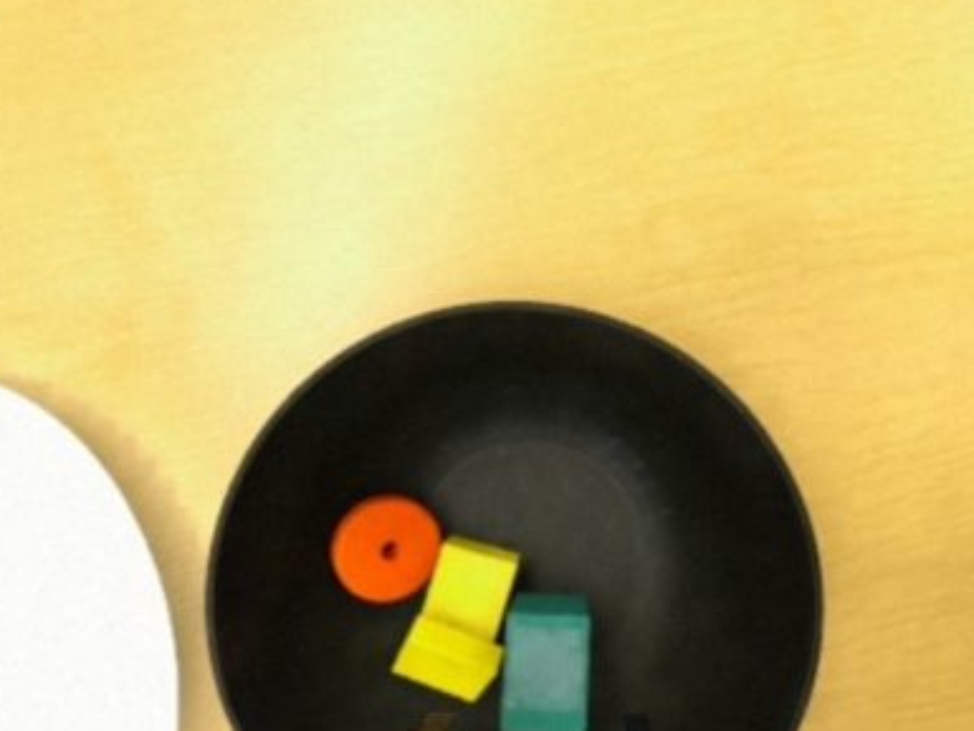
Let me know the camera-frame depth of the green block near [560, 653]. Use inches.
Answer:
About 7.5 inches.
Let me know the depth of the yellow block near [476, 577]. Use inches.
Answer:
About 8.4 inches.
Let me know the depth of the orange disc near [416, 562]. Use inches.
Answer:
About 8.5 inches.
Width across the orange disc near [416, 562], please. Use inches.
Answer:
Close to 1.4 inches.
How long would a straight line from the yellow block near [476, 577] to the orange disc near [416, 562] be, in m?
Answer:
~0.023 meters
